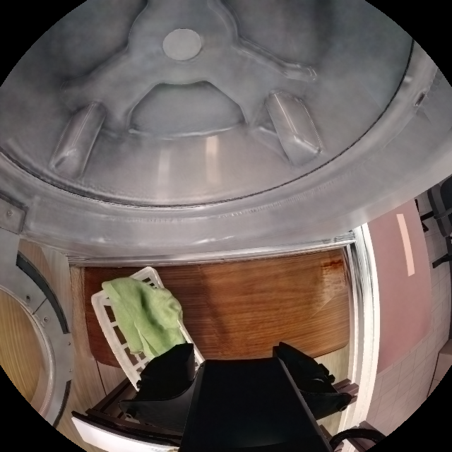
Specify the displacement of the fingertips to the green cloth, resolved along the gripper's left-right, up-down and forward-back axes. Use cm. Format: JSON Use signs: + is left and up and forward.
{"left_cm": 7.5, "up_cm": 1.2, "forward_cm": 5.8}
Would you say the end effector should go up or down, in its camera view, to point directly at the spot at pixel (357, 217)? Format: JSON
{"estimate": "up"}
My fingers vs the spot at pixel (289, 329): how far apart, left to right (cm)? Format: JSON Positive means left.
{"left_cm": -8.7}
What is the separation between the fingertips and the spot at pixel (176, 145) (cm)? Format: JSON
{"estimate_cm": 19.8}
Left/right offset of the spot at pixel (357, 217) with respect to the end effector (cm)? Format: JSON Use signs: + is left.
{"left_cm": -11.2}
